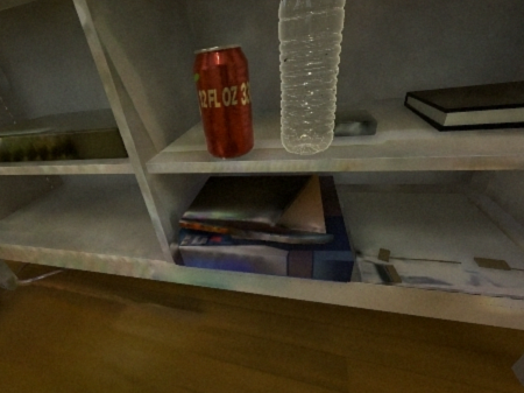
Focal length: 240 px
Prompt: Find the true width of the red soda can at (220, 127). No need to be exact. Tell me briefly.
Response: About 6 centimeters across.

Prompt: So which is further, the red soda can at (220, 127) or the clear plastic bottle at (302, 86)? Tell me briefly.
Response: I think the red soda can.

